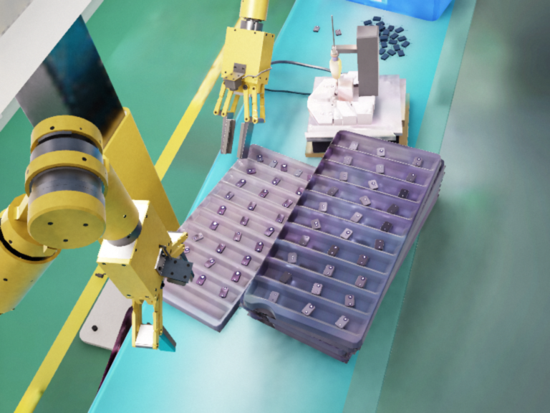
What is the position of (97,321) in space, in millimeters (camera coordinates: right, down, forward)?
(-544, 351, 1939)

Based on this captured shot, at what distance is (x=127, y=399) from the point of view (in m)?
1.00

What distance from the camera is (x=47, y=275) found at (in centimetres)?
210.7

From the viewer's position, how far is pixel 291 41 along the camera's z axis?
1500 millimetres

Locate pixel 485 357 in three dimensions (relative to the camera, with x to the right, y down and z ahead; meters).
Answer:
(0.323, 0.231, 0.971)

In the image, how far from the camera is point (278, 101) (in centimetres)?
137.9

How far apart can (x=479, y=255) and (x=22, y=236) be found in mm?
773

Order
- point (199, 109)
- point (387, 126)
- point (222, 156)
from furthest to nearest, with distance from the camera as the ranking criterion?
point (199, 109) → point (222, 156) → point (387, 126)

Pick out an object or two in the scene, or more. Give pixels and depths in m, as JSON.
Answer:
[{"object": "stacked tray", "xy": [426, 201], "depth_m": 1.023}]

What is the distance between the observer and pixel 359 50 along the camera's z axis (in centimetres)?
112.6

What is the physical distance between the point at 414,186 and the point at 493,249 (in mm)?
193

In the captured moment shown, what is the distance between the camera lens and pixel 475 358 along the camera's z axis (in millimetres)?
973

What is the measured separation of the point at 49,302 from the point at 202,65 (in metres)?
1.18

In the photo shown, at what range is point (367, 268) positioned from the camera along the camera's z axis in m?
0.94

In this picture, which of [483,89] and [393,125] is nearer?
[393,125]

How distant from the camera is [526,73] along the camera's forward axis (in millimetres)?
1333

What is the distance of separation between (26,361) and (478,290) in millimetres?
1437

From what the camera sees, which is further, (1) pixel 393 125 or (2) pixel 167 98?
(2) pixel 167 98
